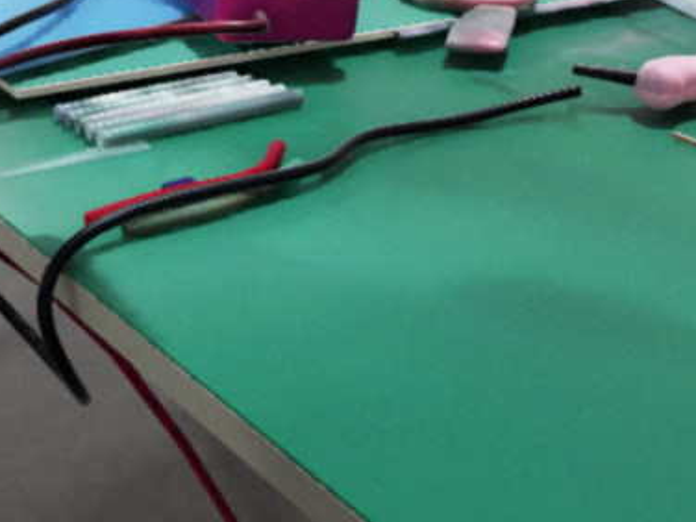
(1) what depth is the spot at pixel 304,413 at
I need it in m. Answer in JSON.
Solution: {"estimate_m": 0.434}
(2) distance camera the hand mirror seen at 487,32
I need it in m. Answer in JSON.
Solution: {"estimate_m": 0.719}
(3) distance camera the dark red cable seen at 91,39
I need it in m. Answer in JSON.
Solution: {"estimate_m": 0.642}
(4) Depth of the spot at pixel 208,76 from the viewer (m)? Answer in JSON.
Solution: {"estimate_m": 0.673}
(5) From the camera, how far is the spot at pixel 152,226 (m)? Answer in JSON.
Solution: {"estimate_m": 0.538}
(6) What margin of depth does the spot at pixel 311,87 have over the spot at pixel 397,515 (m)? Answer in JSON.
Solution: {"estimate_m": 0.295}
